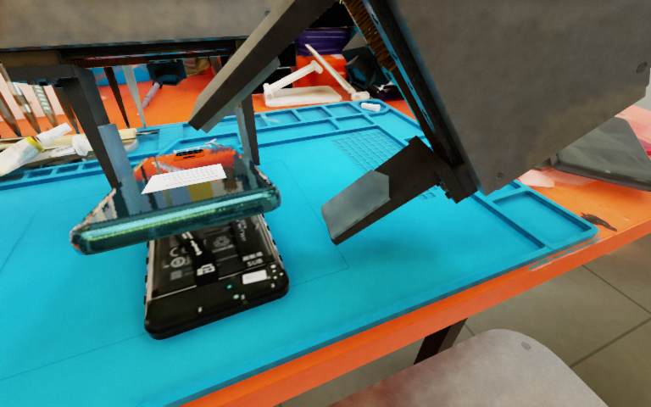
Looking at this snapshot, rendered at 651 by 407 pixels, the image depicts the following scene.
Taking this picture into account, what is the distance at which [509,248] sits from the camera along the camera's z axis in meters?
0.20

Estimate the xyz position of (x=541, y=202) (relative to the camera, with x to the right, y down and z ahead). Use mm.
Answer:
(174, -1, 236)

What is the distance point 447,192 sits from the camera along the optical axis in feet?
0.51

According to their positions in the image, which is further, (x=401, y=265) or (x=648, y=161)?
(x=648, y=161)

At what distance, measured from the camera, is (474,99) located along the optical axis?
0.12 meters

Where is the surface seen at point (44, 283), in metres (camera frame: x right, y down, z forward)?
(-0.162, 0.046, 0.169)

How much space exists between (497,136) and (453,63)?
45mm

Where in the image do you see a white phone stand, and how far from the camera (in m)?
(273, 96), 0.412 m

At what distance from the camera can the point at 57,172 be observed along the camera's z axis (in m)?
0.26

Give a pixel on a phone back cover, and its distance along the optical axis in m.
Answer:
(128, 216), 0.104 m

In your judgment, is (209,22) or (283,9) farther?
(209,22)

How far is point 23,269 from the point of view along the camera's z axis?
17.7 cm

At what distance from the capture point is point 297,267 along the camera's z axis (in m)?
0.18

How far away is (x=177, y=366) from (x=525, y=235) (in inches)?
8.85

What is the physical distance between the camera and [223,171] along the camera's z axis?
15.5 centimetres

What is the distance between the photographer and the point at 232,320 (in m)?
0.15

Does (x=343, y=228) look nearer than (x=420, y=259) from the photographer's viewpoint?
Yes

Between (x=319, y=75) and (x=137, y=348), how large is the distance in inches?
17.01

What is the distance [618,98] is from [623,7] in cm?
4.3
